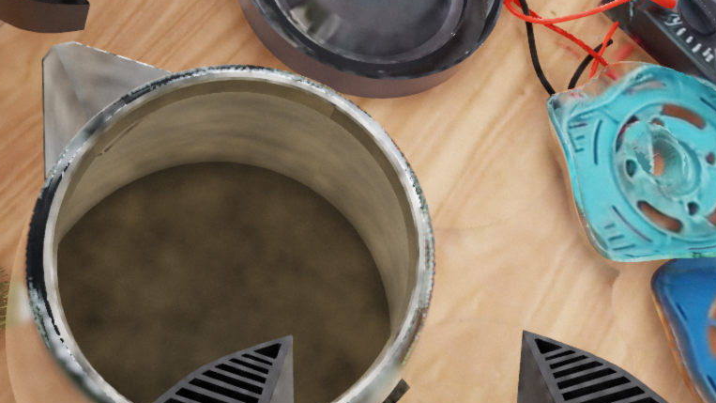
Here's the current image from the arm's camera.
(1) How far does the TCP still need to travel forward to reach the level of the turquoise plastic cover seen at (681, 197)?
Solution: roughly 27.3 cm
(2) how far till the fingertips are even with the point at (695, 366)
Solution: roughly 21.5 cm
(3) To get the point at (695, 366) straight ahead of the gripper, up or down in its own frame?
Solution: down
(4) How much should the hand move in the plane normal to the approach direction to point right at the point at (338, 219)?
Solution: 2.8 cm to the left / 4.1 cm down
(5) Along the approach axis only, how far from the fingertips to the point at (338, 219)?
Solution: roughly 20.7 cm
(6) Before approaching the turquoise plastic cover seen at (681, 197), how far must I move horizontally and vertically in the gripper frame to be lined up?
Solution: 16.2 cm to the right / 5.2 cm down
